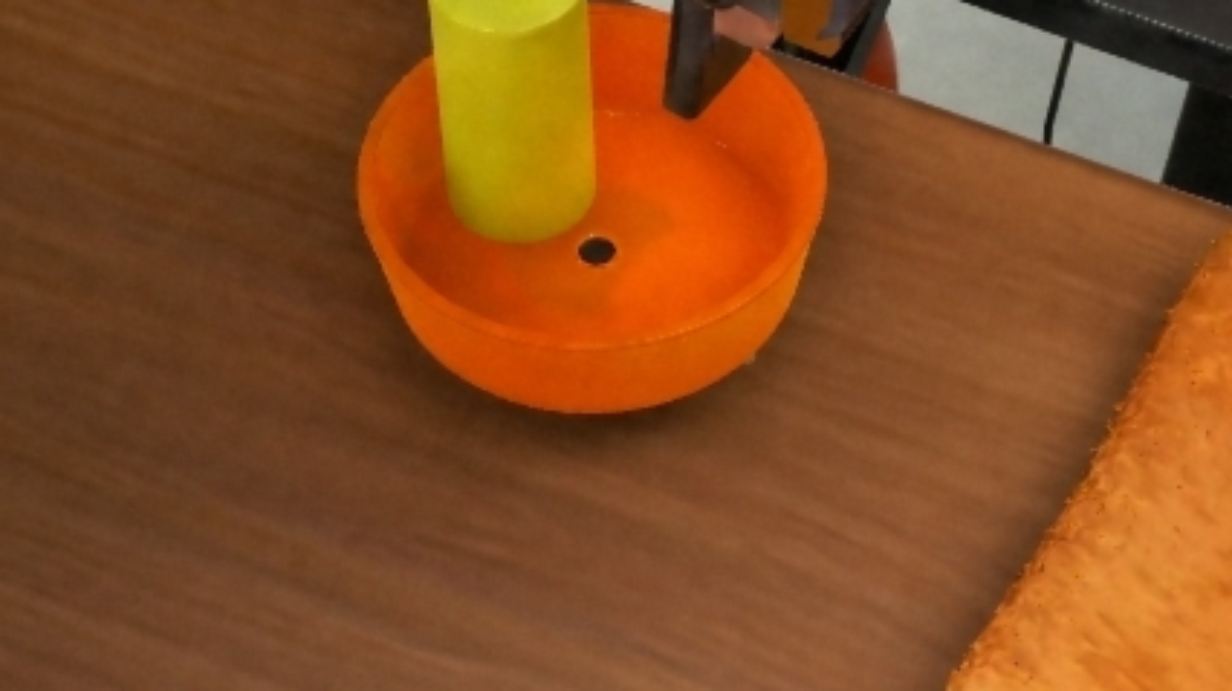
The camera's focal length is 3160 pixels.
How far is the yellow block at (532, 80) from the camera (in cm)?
60.3
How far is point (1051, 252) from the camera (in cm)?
64.7
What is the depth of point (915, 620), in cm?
59.4
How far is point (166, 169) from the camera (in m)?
0.633
